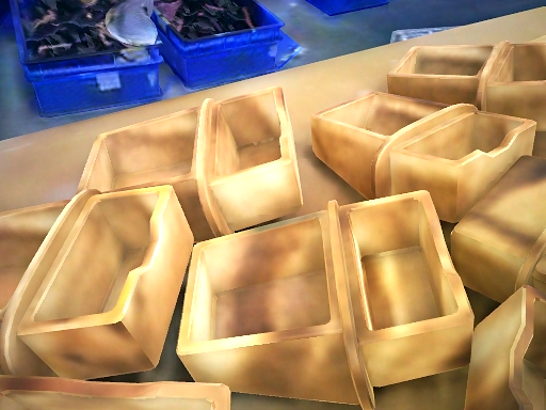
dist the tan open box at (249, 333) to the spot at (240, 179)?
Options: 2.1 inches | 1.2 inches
2.1 inches
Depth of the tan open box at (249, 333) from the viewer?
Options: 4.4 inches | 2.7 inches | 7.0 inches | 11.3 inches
7.0 inches
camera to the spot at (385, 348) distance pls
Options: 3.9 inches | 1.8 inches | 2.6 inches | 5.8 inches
5.8 inches
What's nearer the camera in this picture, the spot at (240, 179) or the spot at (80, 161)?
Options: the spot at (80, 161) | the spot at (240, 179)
the spot at (240, 179)
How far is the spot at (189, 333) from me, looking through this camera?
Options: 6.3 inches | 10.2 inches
6.3 inches
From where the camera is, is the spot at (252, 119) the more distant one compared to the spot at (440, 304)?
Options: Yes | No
Yes
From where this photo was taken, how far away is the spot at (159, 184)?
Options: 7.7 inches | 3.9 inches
7.7 inches
